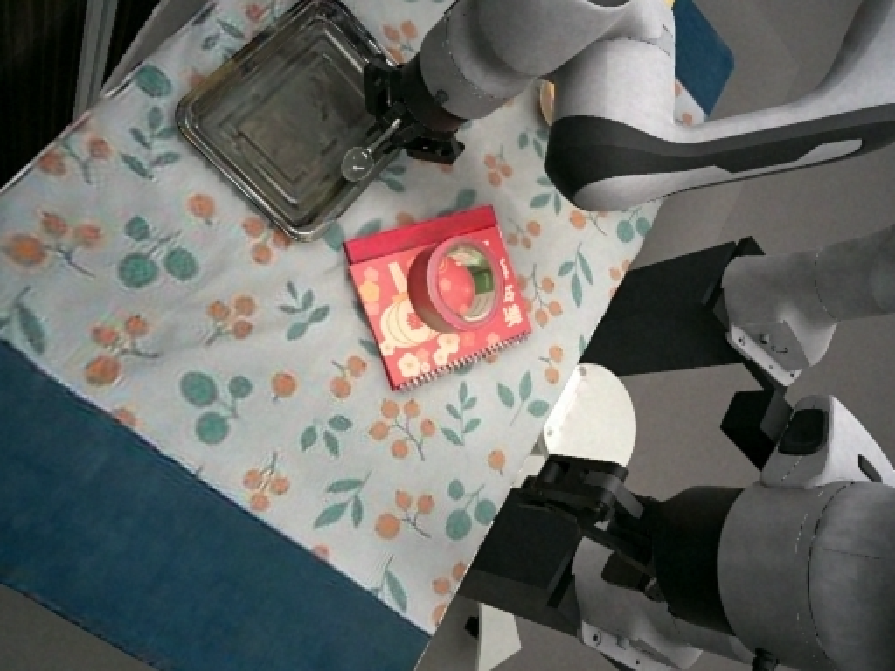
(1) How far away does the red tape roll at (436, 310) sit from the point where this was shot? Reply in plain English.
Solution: From the lens, the red tape roll at (436, 310) is about 746 mm away.
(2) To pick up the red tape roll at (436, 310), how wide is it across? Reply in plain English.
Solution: The real-world width of the red tape roll at (436, 310) is close to 113 mm.
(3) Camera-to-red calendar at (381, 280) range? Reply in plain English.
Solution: The estimated depth of the red calendar at (381, 280) from the camera is 763 mm.
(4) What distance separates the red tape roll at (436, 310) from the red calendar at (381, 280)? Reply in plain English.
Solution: The direct distance between the red tape roll at (436, 310) and the red calendar at (381, 280) works out to 71 mm.
